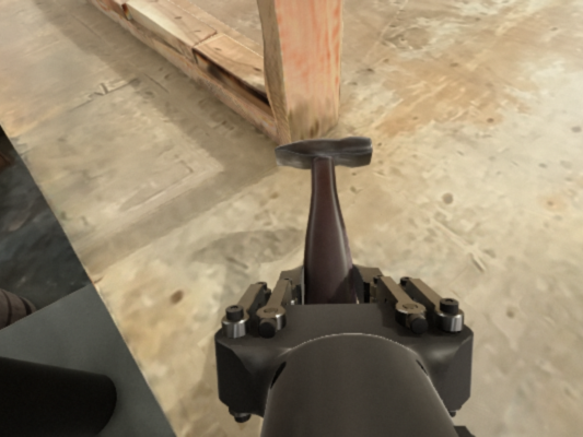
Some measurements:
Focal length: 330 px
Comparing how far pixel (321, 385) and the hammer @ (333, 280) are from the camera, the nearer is pixel (321, 385).
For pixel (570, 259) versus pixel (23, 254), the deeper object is pixel (23, 254).
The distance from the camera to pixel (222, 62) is 38 centimeters.
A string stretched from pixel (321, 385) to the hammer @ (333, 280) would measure 14 centimeters.
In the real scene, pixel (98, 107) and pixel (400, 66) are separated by 40 centimeters, point to point.
